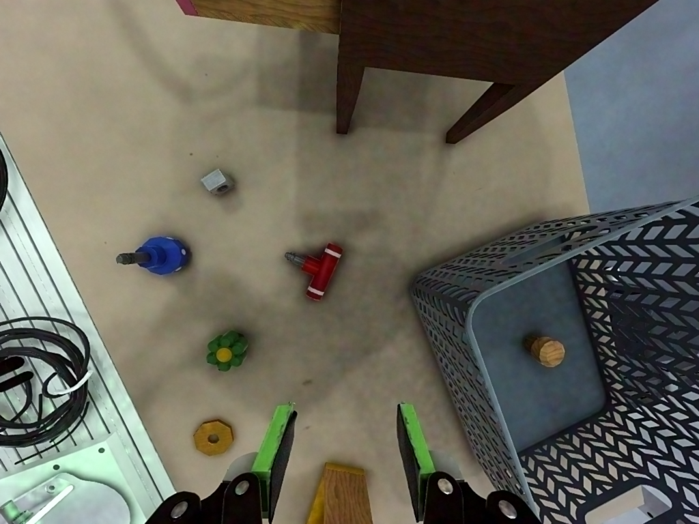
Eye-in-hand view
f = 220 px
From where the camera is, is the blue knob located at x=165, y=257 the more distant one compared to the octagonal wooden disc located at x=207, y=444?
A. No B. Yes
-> A. No
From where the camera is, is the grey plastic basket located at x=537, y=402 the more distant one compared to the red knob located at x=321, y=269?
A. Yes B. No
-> A. Yes
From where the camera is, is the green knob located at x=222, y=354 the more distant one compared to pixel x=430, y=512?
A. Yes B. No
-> A. Yes
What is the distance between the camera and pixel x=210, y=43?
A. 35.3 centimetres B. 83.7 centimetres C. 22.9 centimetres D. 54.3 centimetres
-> C. 22.9 centimetres
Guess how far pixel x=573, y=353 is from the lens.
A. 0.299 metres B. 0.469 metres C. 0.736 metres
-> A. 0.299 metres
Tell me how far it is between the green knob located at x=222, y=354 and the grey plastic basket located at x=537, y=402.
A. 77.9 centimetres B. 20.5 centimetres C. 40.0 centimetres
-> C. 40.0 centimetres
